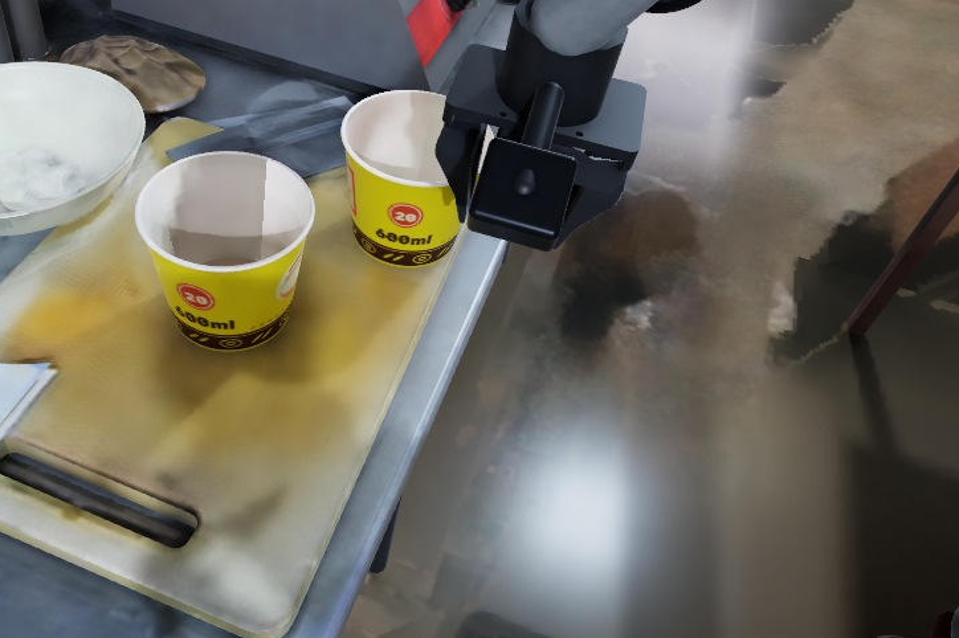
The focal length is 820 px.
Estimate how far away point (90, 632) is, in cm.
45.4
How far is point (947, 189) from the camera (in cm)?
154.5
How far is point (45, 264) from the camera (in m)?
0.62
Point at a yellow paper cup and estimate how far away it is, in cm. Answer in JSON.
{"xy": [215, 278], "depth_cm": 50.5}
